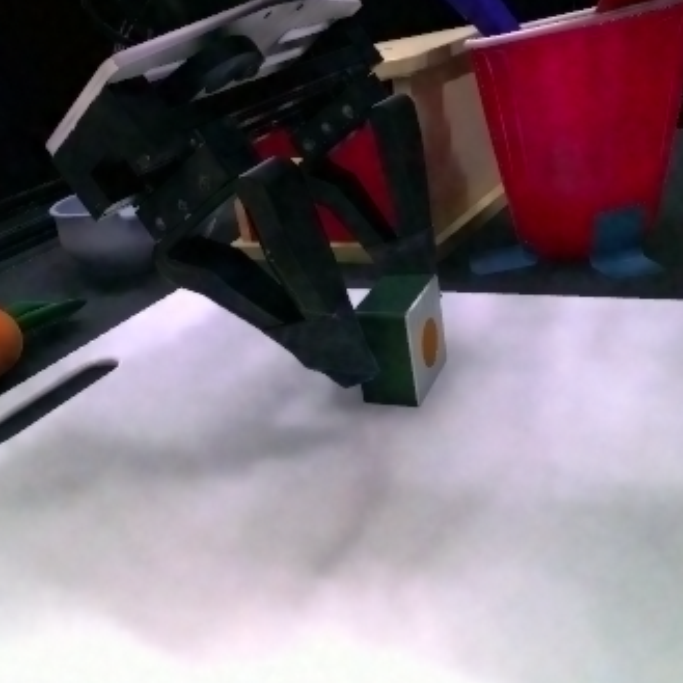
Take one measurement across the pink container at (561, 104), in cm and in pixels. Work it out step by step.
Real size: about 11.5 cm
Edges: (582, 10), (589, 261)
Size in the image = sqrt((589 - 582)^2 + (261 - 10)^2) = 251 px
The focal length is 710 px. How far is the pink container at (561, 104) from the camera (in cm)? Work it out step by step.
Depth = focal length * real size / size in the image = 710 * 11.5 / 251 = 32.5 cm
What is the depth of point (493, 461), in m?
0.21
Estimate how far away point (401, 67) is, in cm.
35.4
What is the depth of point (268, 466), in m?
0.23
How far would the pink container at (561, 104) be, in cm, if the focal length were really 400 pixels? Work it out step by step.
Depth = focal length * real size / size in the image = 400 * 11.5 / 251 = 18.3 cm
